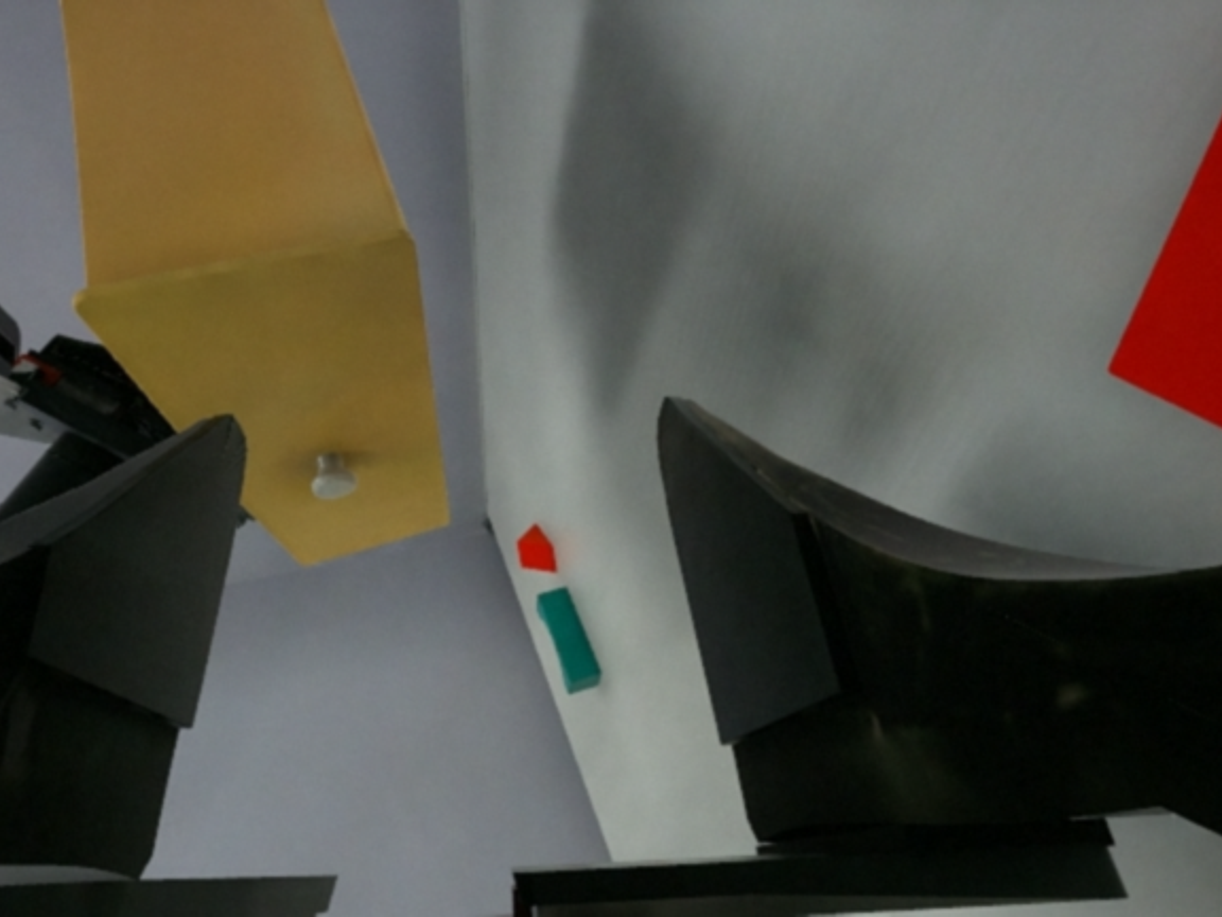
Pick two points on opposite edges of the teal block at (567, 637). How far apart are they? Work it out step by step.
Real span: about 7.9 cm
Edge pixels: (550, 590), (587, 689)
Span in the image = sqrt((587 - 550)^2 + (689 - 590)^2) = 106 px
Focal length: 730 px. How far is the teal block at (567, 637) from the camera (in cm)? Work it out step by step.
Distance from the camera = focal length * real span / span in the image = 730 * 7.9 / 106 = 54.4 cm
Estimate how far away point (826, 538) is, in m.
0.09
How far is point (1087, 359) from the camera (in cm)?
13.2
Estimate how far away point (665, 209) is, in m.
0.27
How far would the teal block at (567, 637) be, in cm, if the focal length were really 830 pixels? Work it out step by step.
Distance from the camera = focal length * real span / span in the image = 830 * 7.9 / 106 = 61.9 cm
